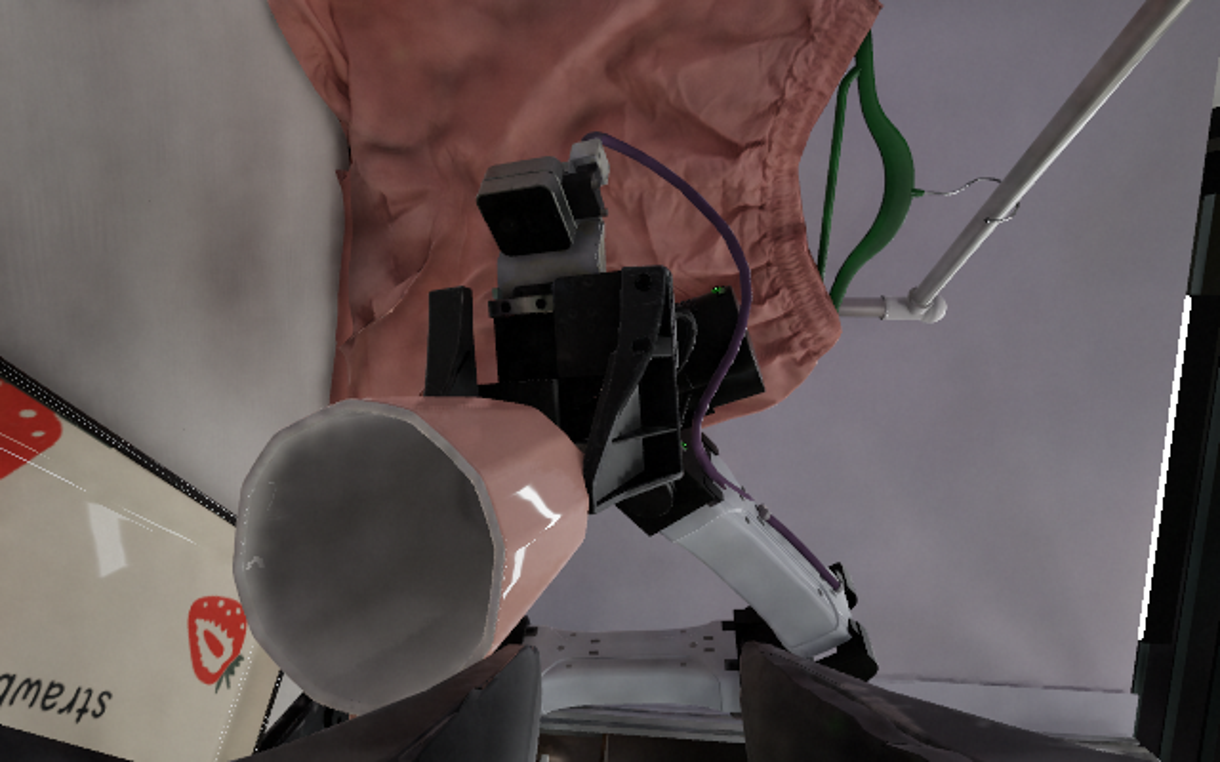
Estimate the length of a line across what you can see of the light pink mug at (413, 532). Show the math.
Physical span ≈ 11.1 cm
Edge pixels: (240, 602), (582, 465)
Apparent span = sqrt((582 - 240)^2 + (602 - 465)^2) = 368 px
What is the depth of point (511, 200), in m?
0.311
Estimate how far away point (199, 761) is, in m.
0.370
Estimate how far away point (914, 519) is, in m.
0.868
